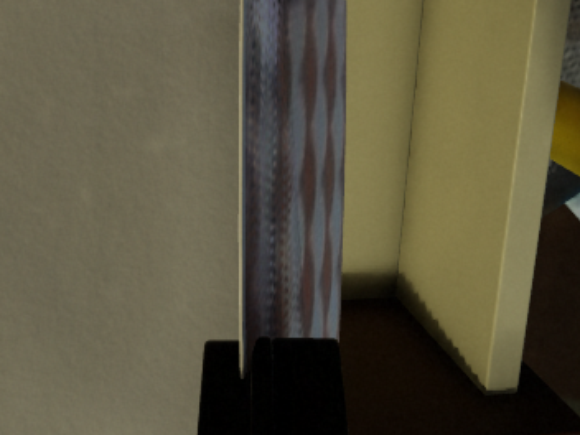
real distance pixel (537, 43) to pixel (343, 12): 180 millimetres
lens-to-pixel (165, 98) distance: 133 millimetres
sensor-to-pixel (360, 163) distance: 394 millimetres
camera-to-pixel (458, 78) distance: 354 millimetres
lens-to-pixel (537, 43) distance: 308 millimetres
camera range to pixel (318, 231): 131 millimetres
